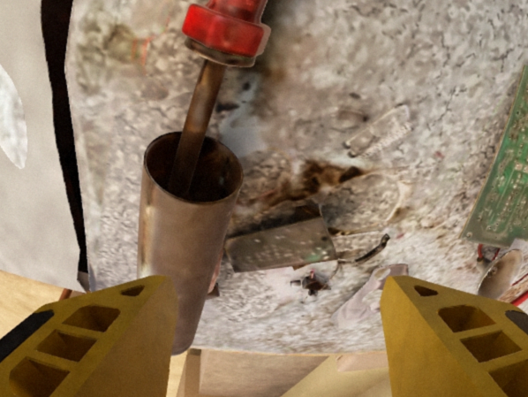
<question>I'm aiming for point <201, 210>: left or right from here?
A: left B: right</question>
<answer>A</answer>
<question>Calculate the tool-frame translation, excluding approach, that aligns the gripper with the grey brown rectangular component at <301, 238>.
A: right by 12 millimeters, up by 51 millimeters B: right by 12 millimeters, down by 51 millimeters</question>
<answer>B</answer>
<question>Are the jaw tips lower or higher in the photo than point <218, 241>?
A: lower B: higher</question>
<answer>A</answer>
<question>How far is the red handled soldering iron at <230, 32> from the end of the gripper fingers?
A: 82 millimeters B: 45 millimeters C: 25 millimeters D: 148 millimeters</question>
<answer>A</answer>
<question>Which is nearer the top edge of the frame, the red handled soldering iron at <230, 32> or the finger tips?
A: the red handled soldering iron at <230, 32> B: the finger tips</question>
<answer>A</answer>
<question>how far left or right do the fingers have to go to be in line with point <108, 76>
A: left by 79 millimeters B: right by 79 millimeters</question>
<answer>A</answer>
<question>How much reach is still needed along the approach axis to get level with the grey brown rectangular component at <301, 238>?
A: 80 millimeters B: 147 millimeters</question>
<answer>A</answer>
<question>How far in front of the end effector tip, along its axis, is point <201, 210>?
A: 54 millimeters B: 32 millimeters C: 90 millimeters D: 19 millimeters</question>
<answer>B</answer>
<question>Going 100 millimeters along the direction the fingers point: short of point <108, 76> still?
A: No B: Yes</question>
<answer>A</answer>
